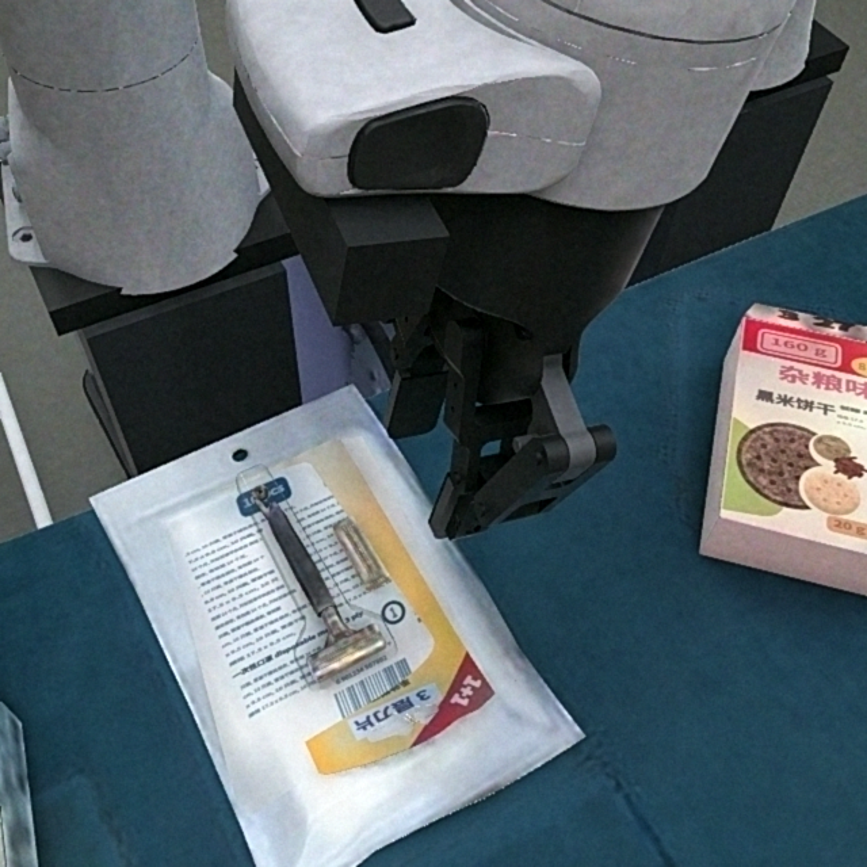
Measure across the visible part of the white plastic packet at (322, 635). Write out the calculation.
Physical span ≈ 16.5 cm
Endpoints: (185, 698), (474, 567)
Span in pixels = √((474 - 185)² + (698 - 567)²) = 317 px
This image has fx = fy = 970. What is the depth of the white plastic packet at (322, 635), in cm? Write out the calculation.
Distance from the camera = focal length × physical span / span in pixels = 970 × 16.5 / 317 = 50.5 cm
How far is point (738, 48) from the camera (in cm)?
21.4
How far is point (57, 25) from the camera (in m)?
0.492
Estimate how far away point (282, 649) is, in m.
0.499
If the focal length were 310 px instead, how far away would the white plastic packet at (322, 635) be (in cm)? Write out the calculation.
Distance from the camera = focal length × physical span / span in pixels = 310 × 16.5 / 317 = 16.1 cm
